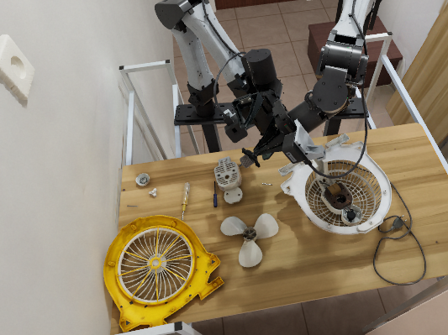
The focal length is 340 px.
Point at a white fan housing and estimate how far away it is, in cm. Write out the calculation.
Position in the image: (296, 186)
Edges: (299, 204), (390, 184)
Size in pixels = √((390 - 299)² + (204 - 184)²) = 93 px
Physical size ≈ 24.3 cm
Depth = focal length · physical size / size in pixels = 340 · 24.3 / 93 = 88.8 cm
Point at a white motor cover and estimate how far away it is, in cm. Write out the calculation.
Position in the image: (232, 187)
Edges: (217, 184), (241, 176)
Size in pixels = √((241 - 217)² + (184 - 176)²) = 25 px
Physical size ≈ 7.1 cm
Depth = focal length · physical size / size in pixels = 340 · 7.1 / 25 = 96.6 cm
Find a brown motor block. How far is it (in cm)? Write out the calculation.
Position in the image: (335, 187)
Edges: (330, 185), (346, 206)
Size in pixels = √((346 - 330)² + (206 - 185)²) = 26 px
Physical size ≈ 7.3 cm
Depth = focal length · physical size / size in pixels = 340 · 7.3 / 26 = 95.5 cm
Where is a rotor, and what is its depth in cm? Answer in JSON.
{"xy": [249, 158], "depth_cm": 66.8}
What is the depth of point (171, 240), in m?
0.91
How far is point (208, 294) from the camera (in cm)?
81.6
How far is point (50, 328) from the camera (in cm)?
58.8
